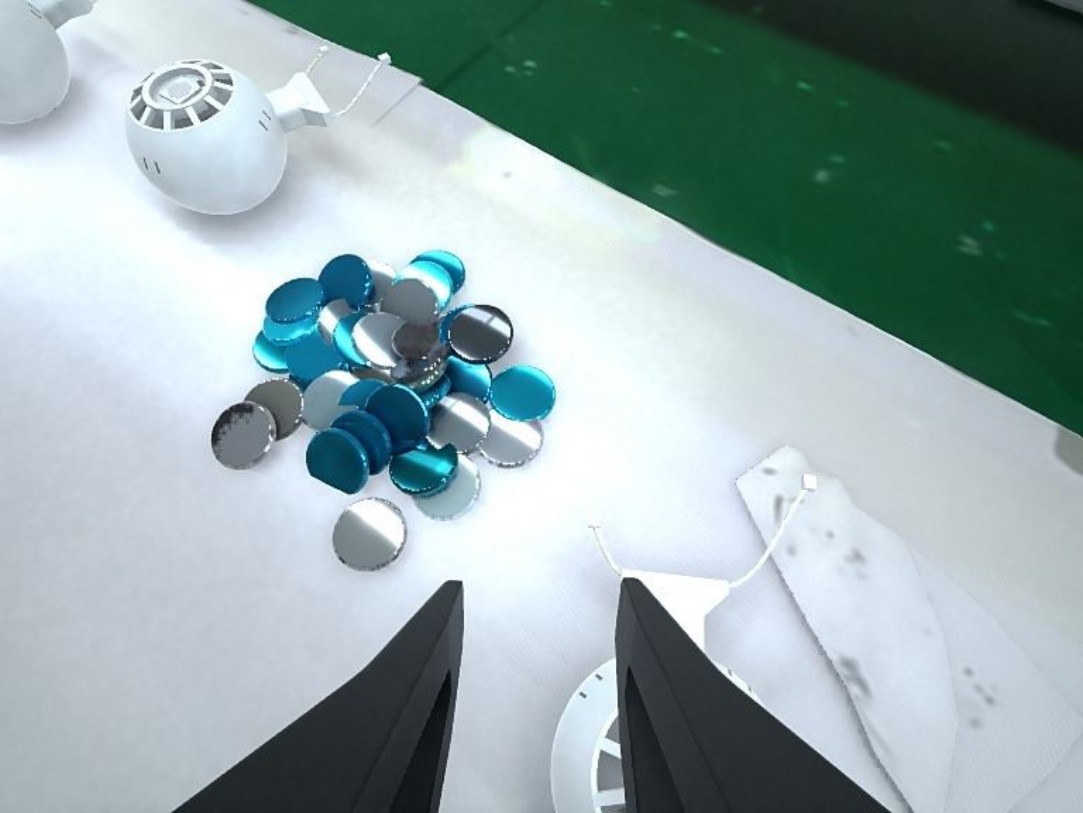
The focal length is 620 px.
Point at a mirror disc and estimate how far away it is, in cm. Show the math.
Pixel: (519, 383)
Edges: (489, 393), (555, 393)
Size in the image = 555 − 489 = 66 px
Real size ≈ 2.7 cm
Depth = focal length × real size ÷ size in the image = 620 × 2.7 ÷ 66 = 25.4 cm
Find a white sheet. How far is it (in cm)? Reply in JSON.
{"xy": [945, 709], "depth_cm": 20.3}
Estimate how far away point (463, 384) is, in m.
0.256
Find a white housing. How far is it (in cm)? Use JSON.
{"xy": [213, 164], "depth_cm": 26.3}
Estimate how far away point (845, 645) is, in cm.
21.1
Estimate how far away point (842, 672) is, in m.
0.206
